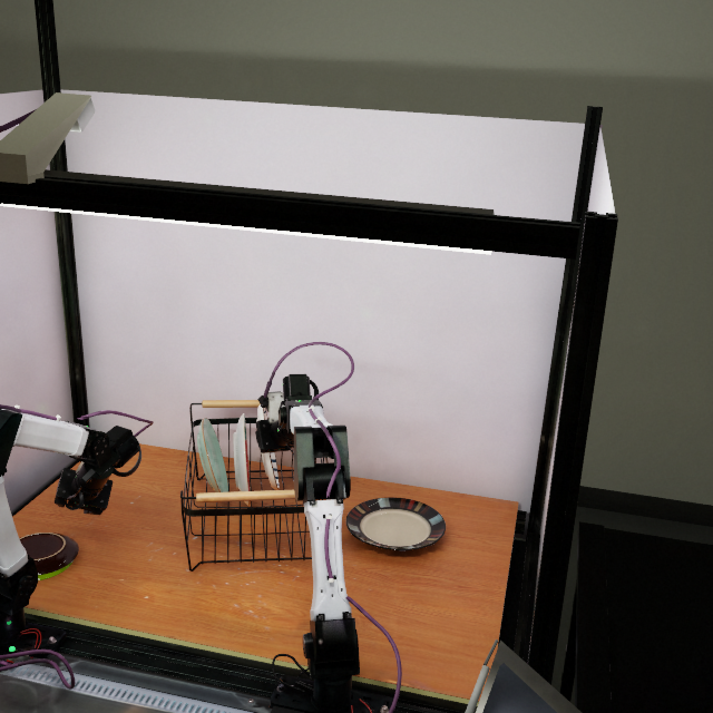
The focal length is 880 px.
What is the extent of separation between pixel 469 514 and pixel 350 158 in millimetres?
866

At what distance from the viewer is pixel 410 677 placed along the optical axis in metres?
1.538

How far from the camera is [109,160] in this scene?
2080 millimetres

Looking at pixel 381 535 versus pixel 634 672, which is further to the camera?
pixel 381 535

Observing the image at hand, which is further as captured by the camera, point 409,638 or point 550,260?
point 550,260

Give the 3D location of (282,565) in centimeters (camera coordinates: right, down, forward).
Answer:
(-15.6, 43.9, 183.9)

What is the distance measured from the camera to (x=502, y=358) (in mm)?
2013

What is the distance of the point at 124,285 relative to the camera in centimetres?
218.6

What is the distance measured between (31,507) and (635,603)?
135.1 cm

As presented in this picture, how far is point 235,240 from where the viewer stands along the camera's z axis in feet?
6.801

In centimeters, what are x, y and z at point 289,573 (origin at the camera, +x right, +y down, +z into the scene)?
(-14.0, 44.9, 181.4)

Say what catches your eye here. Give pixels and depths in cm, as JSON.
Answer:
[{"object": "black wire dish rack", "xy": [240, 495], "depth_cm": 171.3}, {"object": "mint green plate", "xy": [211, 456], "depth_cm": 205.9}, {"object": "beige plate", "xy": [378, 519], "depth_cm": 201.0}]

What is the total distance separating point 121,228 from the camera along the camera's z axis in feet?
6.999

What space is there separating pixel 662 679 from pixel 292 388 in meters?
0.890

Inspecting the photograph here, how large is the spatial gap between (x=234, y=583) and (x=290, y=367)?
1.911 ft

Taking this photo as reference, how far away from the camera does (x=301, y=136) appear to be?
1.950 meters

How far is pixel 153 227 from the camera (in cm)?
211.3

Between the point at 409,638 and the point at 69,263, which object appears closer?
the point at 409,638
